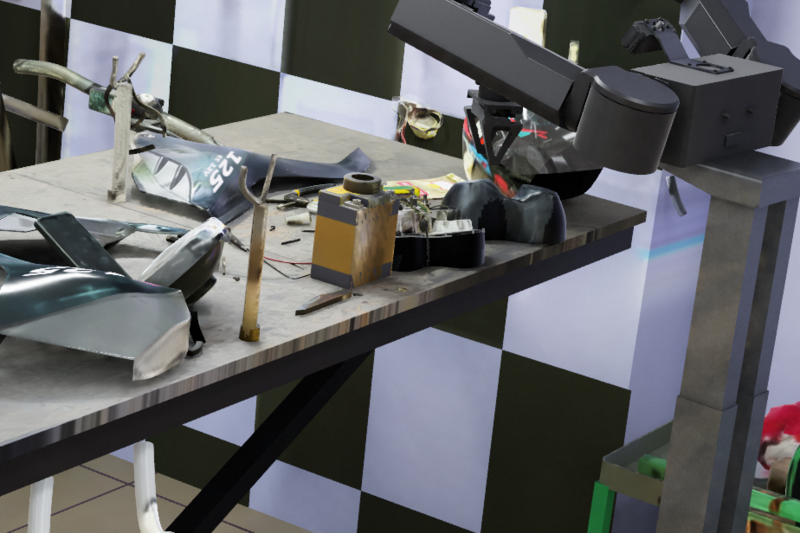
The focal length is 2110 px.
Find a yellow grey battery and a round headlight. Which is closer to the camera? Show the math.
Yellow grey battery: at (366, 231), depth ≈ 305.2 cm
Round headlight: at (186, 266), depth ≈ 277.3 cm
Depths: 277.3 < 305.2
Closer to the camera: round headlight
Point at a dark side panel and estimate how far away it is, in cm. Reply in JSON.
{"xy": [81, 320], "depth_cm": 258.0}
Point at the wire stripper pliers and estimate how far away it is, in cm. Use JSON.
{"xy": [289, 200], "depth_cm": 344.3}
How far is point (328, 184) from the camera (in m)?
3.55
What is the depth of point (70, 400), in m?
2.52
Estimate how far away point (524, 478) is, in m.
4.36
